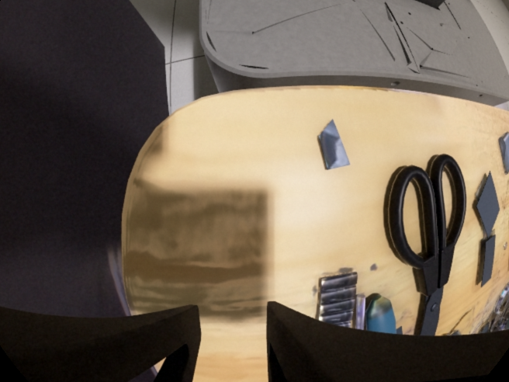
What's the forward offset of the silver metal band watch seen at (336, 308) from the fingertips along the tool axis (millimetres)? 30 mm
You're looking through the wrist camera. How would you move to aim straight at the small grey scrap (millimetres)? right 41 mm / up 60 mm
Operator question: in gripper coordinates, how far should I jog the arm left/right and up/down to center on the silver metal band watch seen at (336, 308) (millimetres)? right 48 mm / down 17 mm
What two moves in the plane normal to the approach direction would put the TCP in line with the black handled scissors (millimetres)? right 99 mm / up 1 mm
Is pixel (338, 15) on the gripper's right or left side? right
